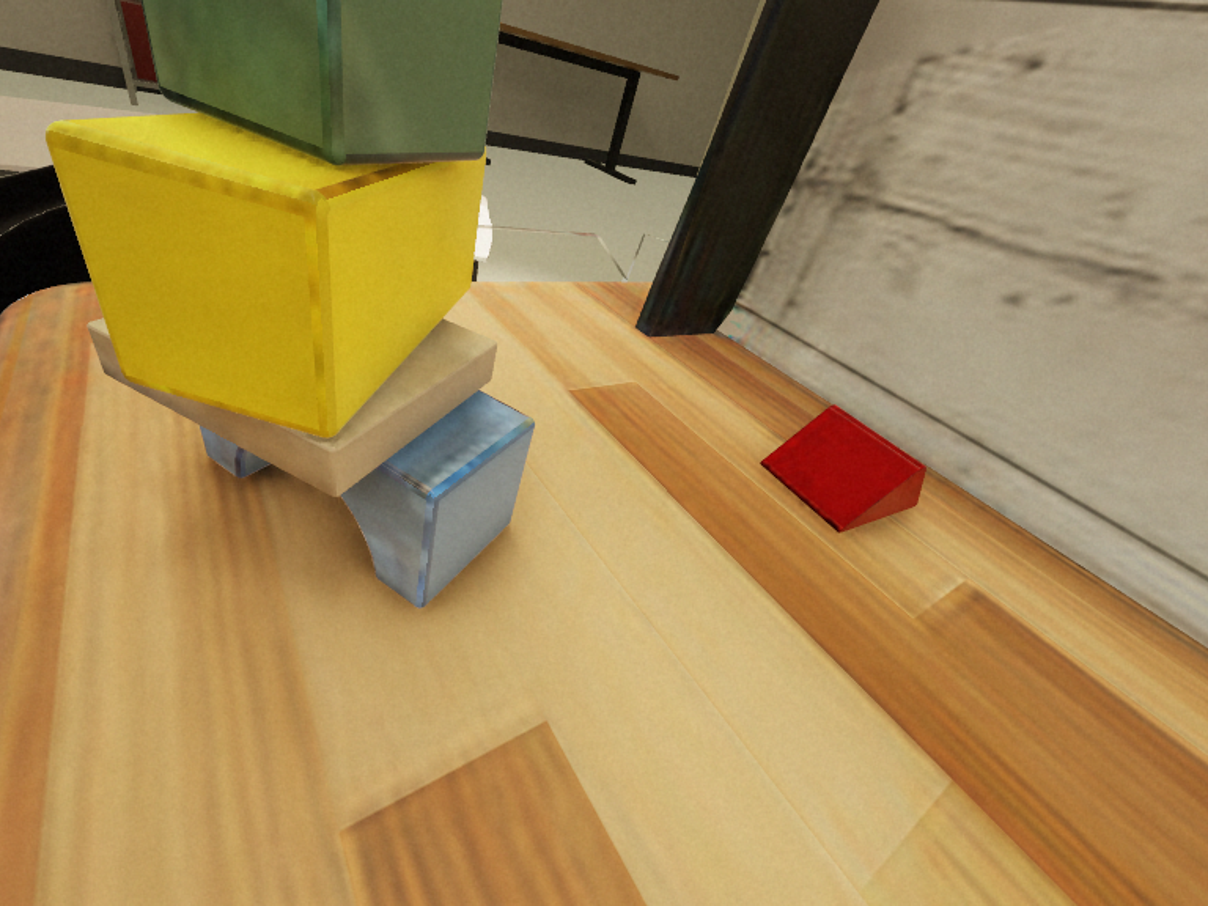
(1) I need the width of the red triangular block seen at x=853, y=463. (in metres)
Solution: 0.035 m
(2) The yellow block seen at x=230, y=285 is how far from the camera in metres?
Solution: 0.053 m
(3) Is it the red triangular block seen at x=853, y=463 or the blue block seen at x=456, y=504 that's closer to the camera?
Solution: the blue block
